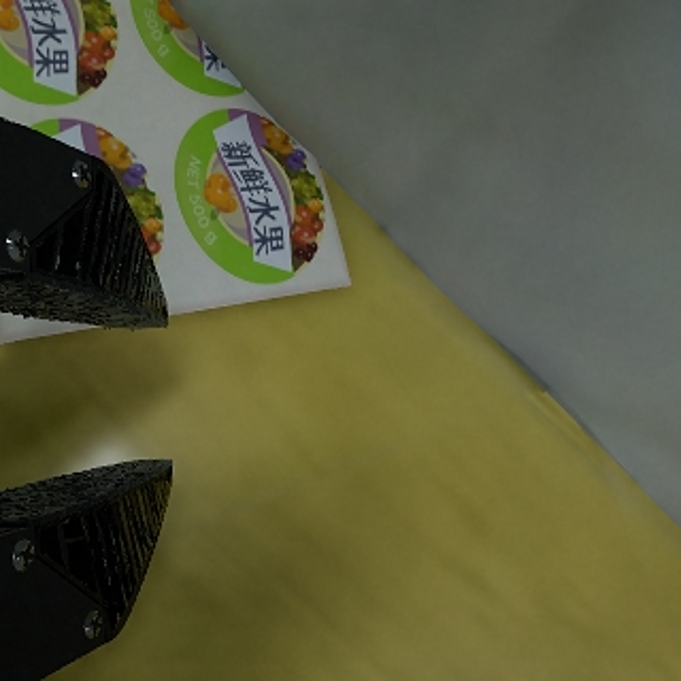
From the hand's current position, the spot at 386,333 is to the right.
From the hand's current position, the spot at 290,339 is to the right.
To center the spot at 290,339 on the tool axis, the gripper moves 0.4 inches to the right and 0.7 inches up.
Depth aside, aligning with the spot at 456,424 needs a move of 2.6 inches to the right and 0.5 inches down.
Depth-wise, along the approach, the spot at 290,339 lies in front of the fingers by 3.0 inches.
